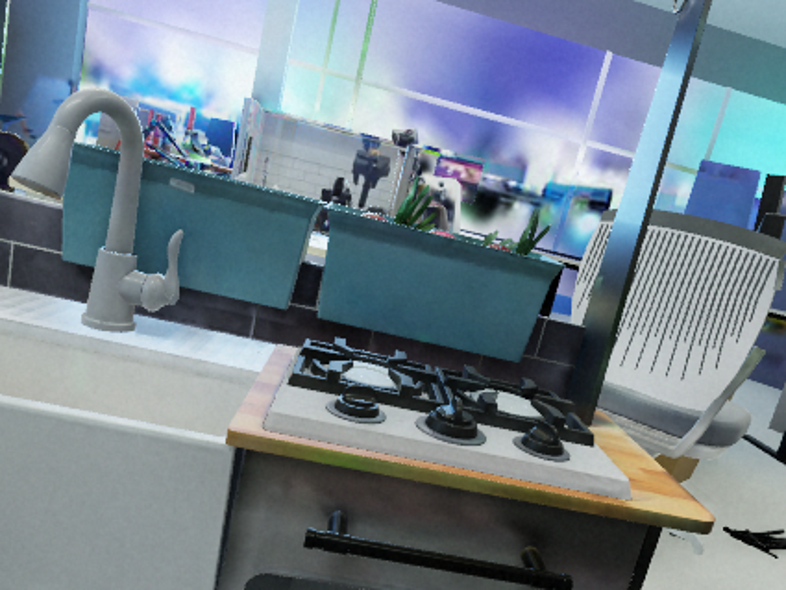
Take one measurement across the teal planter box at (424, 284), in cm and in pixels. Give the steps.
Real size ≈ 23.9 cm
Endpoints: (325, 260), (539, 313)
Size in the image = √((539 − 325)² + (313 − 260)²) = 220 px
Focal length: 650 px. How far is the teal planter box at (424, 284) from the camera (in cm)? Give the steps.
Distance = focal length × real size ÷ size in the image = 650 × 23.9 ÷ 220 = 70.6 cm
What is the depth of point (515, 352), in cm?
73.2
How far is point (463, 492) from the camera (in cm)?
51.7
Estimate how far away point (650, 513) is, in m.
0.514
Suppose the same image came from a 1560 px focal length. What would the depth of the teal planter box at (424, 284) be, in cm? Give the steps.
Distance = focal length × real size ÷ size in the image = 1560 × 23.9 ÷ 220 = 169.5 cm
